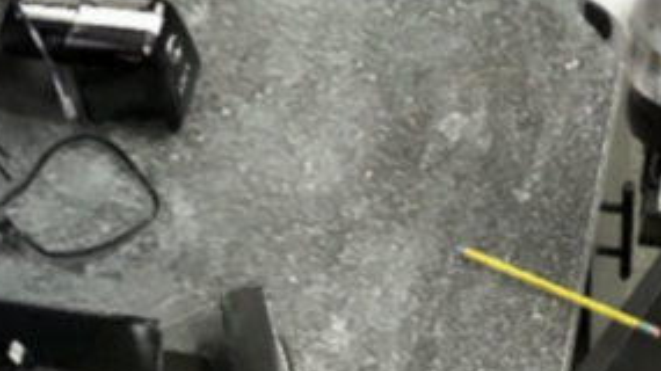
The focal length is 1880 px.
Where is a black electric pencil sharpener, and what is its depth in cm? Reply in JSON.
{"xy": [154, 52], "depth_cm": 154.3}
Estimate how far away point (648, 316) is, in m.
1.579
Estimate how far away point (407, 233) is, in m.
1.561
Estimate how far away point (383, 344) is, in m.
1.509
